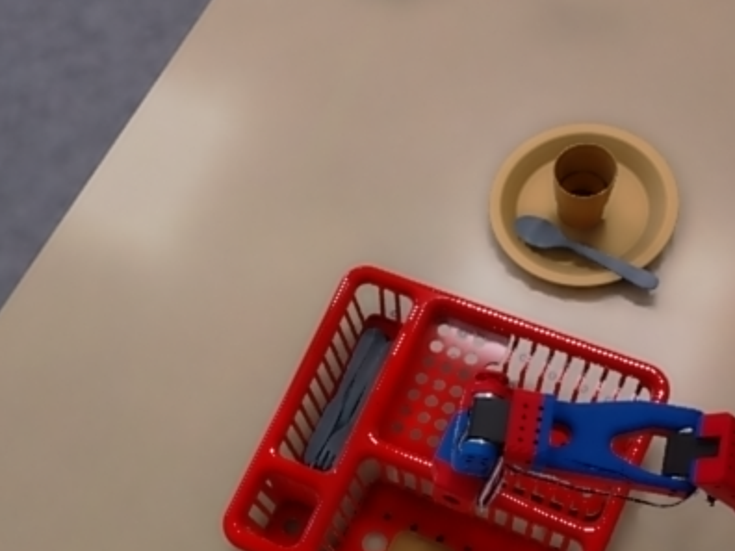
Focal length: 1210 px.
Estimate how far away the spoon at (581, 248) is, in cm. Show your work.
Physical size ≈ 13.8 cm
Endpoints: (514, 222), (658, 278)
Size in the image = sqrt((658 - 514)^2 + (278 - 222)^2) = 155 px
Distance = focal length * physical size / size in the image = 1210 * 13.8 / 155 = 107.7 cm
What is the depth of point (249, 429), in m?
1.100
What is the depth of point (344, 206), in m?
1.159
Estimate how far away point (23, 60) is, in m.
2.229
